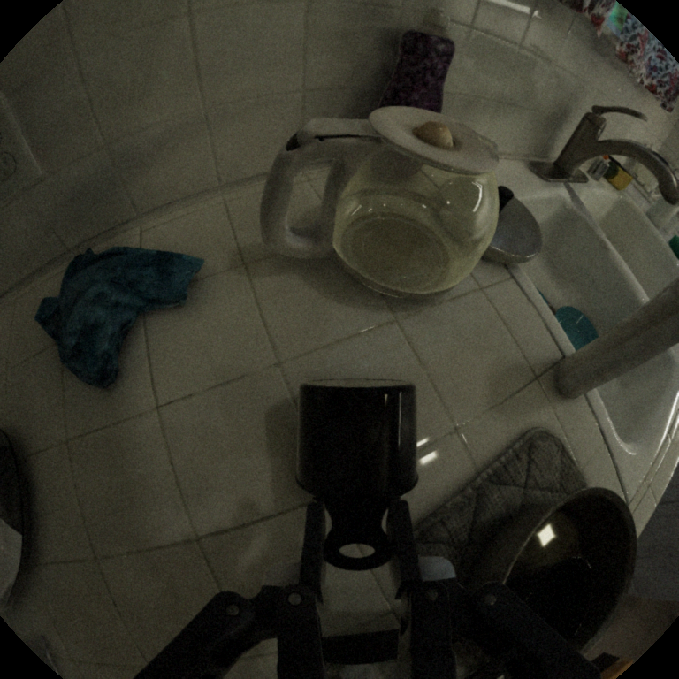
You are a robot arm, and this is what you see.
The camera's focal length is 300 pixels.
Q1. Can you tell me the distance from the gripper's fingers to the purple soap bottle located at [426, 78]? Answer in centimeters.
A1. 37.9 cm.

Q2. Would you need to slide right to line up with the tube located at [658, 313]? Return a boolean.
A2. True

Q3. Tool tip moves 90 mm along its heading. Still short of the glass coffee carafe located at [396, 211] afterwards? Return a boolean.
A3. True

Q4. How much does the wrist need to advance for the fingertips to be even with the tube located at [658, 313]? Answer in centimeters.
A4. 5.6 cm.

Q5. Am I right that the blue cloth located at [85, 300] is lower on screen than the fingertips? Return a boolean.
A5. False.

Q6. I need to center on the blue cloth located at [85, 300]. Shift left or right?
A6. Left.

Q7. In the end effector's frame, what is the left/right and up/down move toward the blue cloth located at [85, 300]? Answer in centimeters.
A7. 23.6 cm to the left; 6.6 cm up.

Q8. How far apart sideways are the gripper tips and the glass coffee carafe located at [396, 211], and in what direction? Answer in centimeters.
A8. 3.0 cm to the right.

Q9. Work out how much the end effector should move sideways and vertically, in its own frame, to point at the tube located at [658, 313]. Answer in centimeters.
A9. 23.1 cm to the right; 7.7 cm up.

